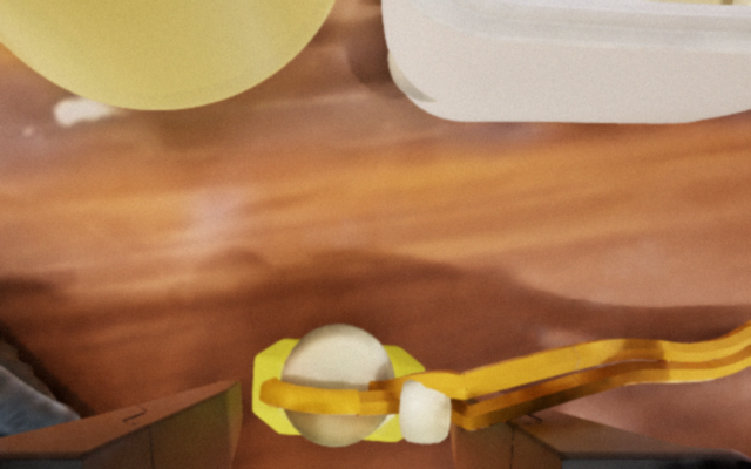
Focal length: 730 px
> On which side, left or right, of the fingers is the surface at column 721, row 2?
right
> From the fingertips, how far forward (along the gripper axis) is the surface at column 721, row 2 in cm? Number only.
0.7
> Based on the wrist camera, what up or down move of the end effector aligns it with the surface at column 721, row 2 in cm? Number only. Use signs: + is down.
-8.8
